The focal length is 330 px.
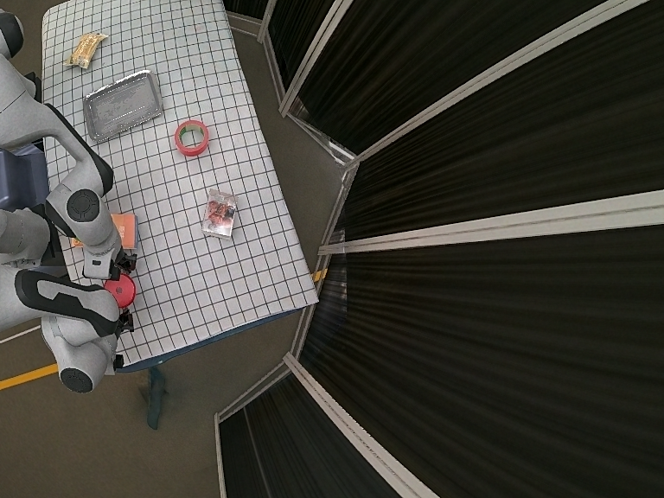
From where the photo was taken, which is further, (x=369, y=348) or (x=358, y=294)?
(x=358, y=294)

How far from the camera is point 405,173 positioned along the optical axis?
1151mm

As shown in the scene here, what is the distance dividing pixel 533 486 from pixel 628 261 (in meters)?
0.378

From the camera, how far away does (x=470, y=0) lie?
2.066 feet

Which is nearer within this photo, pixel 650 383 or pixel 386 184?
pixel 650 383

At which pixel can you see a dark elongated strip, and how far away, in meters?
[156, 386], 1.414 meters

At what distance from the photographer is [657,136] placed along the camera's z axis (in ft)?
1.031

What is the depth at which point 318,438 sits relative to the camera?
36.30 inches

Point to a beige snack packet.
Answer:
(90, 41)

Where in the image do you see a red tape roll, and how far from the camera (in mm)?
(197, 126), 867 mm

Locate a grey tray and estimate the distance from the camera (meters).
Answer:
[115,105], 0.797 meters

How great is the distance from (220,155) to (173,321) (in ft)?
1.683

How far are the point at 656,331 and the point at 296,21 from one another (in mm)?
1579

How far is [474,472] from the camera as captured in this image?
0.462 metres

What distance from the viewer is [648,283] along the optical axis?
30.6 centimetres

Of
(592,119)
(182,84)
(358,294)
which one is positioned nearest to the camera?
(592,119)

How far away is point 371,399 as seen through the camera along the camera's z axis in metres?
0.864

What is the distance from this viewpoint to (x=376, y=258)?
1140 mm

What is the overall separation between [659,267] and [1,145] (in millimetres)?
1063

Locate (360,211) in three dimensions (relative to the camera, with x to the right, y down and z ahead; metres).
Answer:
(0.128, -0.166, 1.423)

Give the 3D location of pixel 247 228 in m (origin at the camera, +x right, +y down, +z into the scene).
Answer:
(-0.250, -0.060, 0.942)
